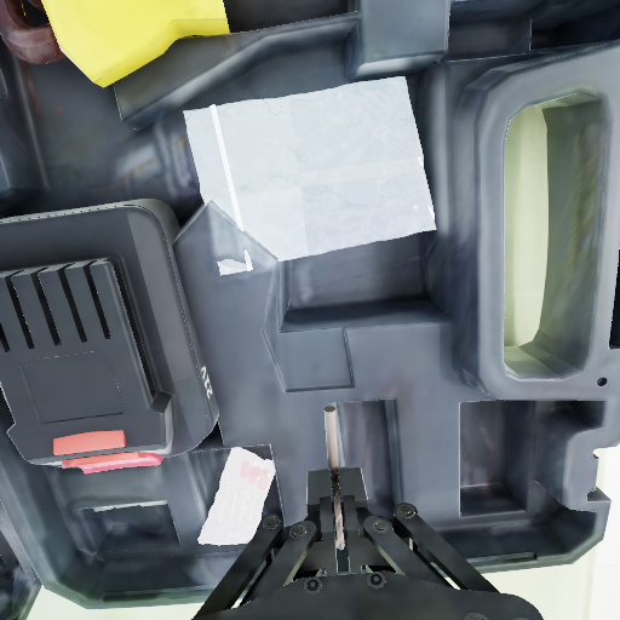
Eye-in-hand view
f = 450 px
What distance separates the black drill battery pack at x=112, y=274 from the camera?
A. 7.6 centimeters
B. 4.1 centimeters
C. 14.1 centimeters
C
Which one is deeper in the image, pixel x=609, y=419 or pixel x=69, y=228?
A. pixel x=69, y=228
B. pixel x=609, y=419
B
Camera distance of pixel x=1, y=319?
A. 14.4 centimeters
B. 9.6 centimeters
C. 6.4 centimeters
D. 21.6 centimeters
A
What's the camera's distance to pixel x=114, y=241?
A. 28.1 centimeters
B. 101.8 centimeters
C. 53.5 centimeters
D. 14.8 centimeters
D
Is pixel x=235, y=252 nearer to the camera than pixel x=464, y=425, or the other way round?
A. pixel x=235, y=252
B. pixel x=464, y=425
A
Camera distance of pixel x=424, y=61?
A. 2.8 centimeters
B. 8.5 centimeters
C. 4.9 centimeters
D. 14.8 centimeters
D
